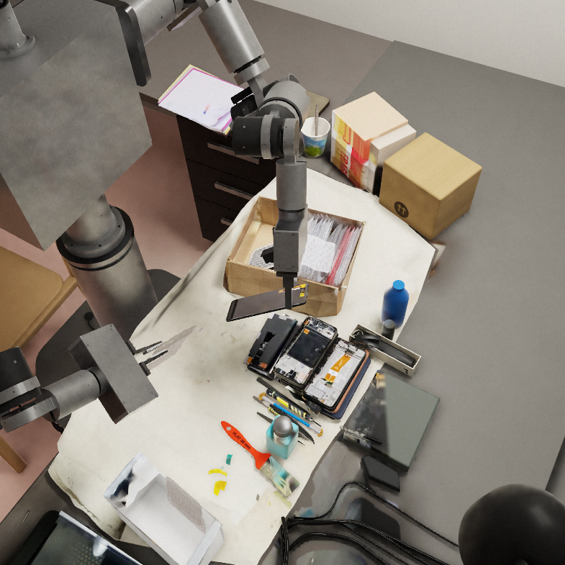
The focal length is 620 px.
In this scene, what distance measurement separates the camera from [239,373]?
1338 mm

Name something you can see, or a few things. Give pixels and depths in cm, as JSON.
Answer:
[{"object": "white box", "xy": [169, 532], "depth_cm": 115.0}, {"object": "desk lamp", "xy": [535, 529], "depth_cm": 53.8}, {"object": "brown carton", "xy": [419, 188], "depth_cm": 144.4}, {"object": "dark flat case", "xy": [381, 412], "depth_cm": 124.7}, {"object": "dark grey phone screen", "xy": [268, 305], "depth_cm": 116.1}]

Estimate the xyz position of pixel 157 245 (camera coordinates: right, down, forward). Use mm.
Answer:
(-515, -155, 2537)

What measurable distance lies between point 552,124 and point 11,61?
56.31 inches

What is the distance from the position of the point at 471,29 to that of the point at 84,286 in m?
1.376

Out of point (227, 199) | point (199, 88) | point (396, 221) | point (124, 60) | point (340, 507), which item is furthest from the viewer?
point (227, 199)

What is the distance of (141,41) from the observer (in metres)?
1.082

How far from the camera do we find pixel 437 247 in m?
1.521

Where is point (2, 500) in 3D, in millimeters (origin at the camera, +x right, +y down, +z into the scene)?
(-895, 696, 1950)

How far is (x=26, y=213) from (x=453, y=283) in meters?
0.941

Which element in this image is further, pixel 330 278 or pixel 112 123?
pixel 330 278

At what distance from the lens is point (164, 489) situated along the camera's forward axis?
1195mm

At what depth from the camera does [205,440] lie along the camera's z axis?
125.3cm

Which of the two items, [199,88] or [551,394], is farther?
[199,88]

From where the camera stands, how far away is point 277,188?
106.1cm

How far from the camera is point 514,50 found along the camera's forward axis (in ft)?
6.150

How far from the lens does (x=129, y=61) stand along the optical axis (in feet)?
3.536

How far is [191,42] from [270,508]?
154.8 centimetres
